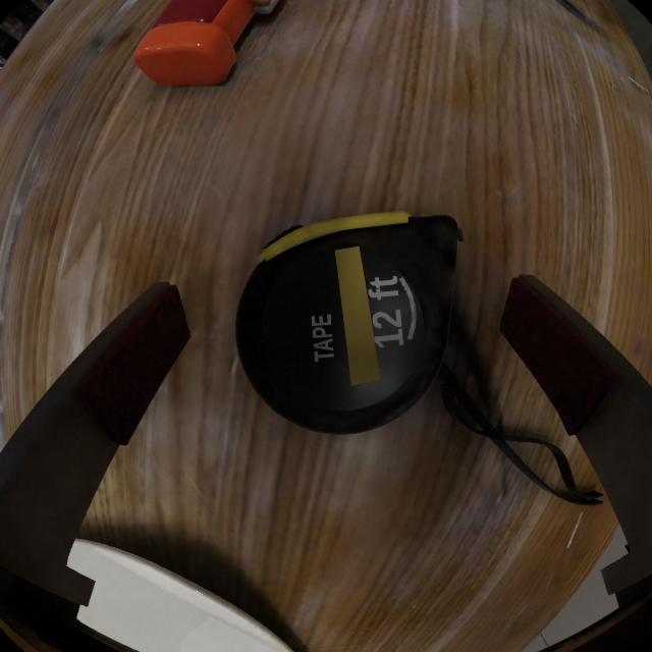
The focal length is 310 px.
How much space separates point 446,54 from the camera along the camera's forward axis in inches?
4.24

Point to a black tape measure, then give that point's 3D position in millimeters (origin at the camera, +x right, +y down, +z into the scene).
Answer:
[338, 345], at (3, 5, 79)

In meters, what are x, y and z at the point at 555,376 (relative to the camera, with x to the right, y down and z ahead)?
(0.048, 0.011, 0.051)

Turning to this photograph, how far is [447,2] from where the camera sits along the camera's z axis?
0.345ft

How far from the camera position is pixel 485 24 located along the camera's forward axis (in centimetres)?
10.5

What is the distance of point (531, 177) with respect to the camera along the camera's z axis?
0.109 m

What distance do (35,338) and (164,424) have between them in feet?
0.339

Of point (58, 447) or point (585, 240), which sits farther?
point (585, 240)

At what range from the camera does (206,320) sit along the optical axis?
0.116 meters

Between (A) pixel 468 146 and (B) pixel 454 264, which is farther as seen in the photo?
(A) pixel 468 146

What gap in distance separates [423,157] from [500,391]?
104mm

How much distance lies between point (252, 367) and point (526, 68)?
213 millimetres

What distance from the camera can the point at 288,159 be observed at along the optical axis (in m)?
0.113

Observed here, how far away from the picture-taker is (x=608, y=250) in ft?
0.354

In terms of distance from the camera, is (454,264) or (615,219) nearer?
(454,264)

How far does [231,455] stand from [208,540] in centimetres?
5.6

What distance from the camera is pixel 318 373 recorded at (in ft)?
0.261

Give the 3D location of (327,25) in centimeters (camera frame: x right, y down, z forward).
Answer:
(0.1, -16.3, 10.9)
